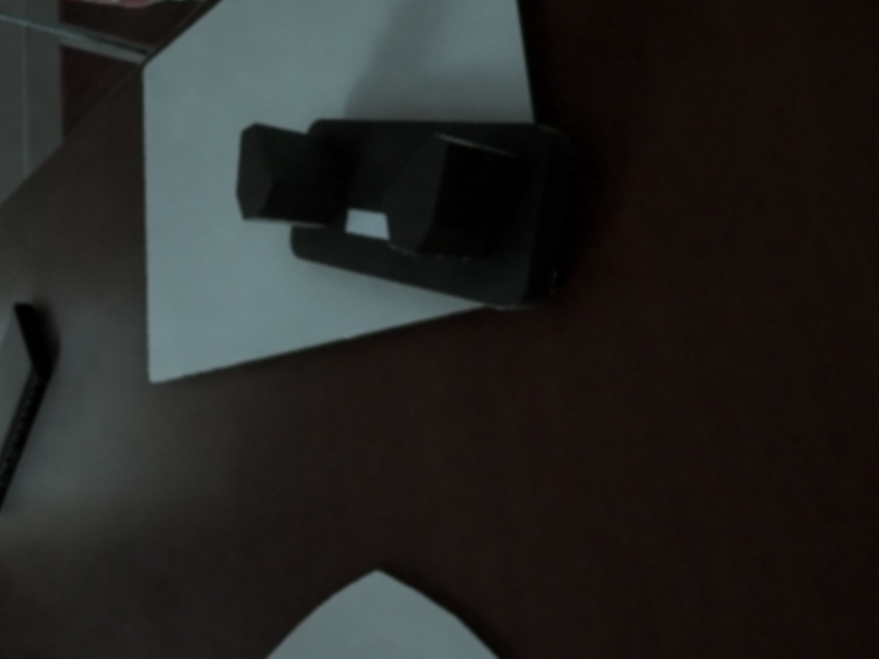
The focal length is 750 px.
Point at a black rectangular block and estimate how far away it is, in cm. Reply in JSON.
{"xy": [476, 221], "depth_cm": 23.0}
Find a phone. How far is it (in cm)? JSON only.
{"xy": [22, 370], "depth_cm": 55.7}
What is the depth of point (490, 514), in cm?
26.4
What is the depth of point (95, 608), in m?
0.473
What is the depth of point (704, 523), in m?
0.212
